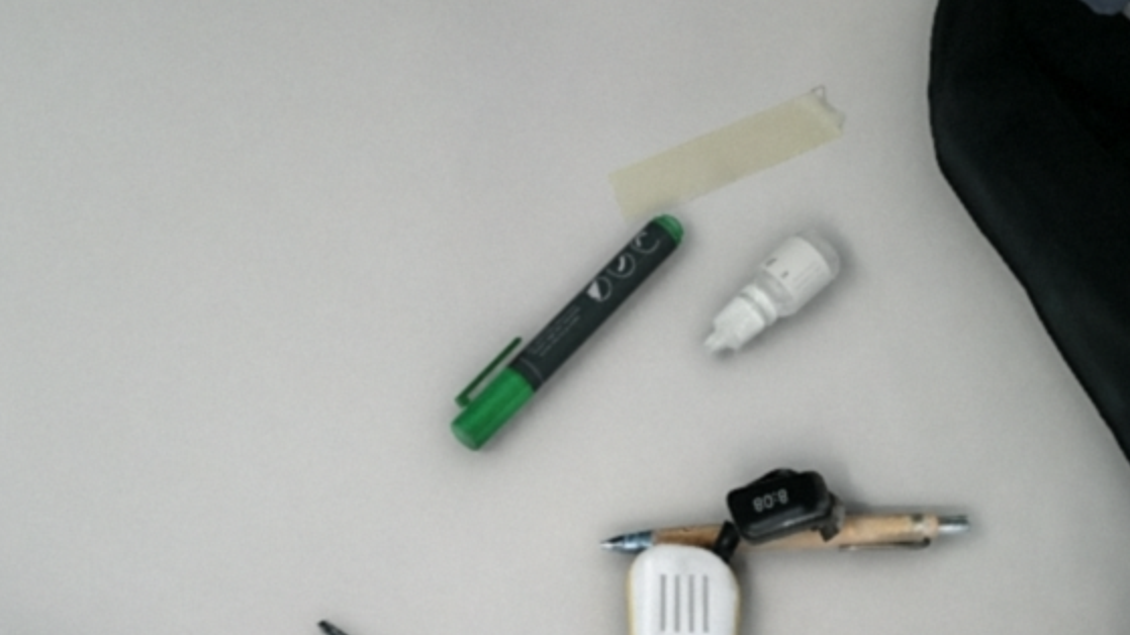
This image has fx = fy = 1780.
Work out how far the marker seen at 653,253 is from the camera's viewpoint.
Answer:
Relative to the camera, the marker seen at 653,253 sits at a depth of 711 mm.
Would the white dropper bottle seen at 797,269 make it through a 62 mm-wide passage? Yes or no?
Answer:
yes
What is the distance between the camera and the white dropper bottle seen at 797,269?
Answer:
Seen from the camera, the white dropper bottle seen at 797,269 lies at a depth of 692 mm.
